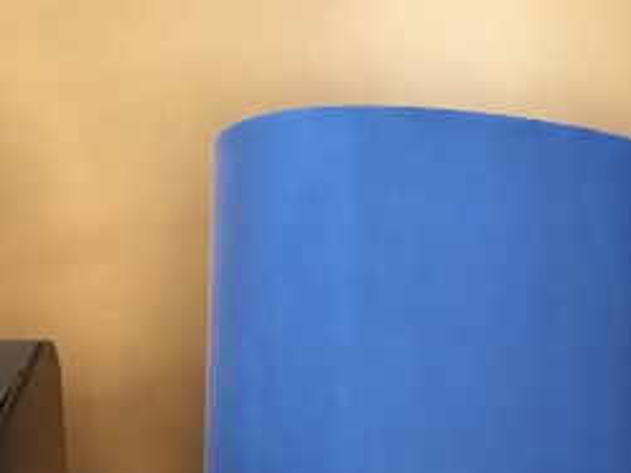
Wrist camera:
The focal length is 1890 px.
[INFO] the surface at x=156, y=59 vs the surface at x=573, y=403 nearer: surface at x=573, y=403
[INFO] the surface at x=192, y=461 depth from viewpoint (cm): 14.5
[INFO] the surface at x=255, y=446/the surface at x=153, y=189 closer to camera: surface at x=255, y=446
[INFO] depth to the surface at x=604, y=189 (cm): 11.0
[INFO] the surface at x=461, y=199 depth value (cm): 10.9
